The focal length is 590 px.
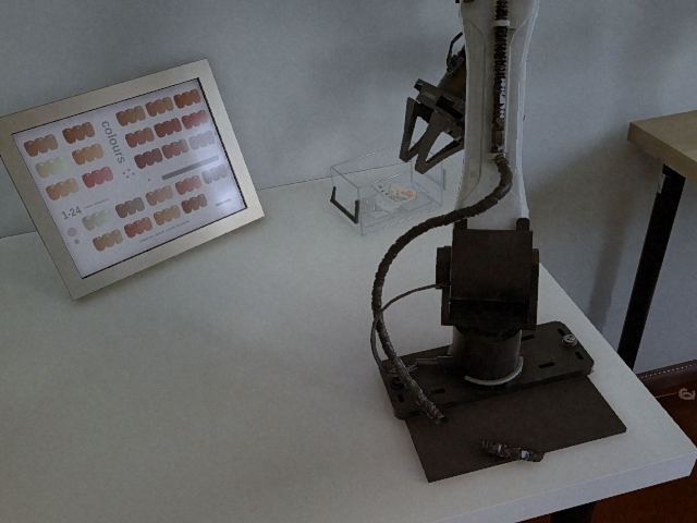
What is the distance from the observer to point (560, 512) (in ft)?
1.996

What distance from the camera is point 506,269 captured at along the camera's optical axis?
0.494m

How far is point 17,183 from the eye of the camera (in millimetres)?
679

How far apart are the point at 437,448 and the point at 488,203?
21.8 centimetres

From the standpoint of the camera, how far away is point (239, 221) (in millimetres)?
829

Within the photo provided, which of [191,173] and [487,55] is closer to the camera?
[487,55]

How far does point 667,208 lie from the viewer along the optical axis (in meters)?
1.041

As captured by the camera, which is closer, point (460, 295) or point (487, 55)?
point (487, 55)

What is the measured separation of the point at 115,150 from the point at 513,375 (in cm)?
54.5

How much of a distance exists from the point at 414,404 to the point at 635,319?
841 mm

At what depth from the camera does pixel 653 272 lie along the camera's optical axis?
1123mm

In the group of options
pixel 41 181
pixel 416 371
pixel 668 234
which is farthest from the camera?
pixel 668 234

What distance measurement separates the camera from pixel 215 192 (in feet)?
2.669

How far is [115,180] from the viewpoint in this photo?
2.437 feet

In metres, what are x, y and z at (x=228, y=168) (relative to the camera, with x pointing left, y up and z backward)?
(0.168, 0.130, -0.820)

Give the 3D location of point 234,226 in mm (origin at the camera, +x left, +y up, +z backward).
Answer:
(160, 50, -826)

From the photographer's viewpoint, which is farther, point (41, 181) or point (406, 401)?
point (41, 181)

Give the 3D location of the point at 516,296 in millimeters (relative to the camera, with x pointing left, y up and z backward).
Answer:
(-145, -30, -505)

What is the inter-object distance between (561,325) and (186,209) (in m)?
0.496

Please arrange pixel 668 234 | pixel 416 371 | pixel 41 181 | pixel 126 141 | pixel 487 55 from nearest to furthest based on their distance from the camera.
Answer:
1. pixel 487 55
2. pixel 416 371
3. pixel 41 181
4. pixel 126 141
5. pixel 668 234

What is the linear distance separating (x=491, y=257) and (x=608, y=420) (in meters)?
0.180

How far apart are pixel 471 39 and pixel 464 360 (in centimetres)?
27.8

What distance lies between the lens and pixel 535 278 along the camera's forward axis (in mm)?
503
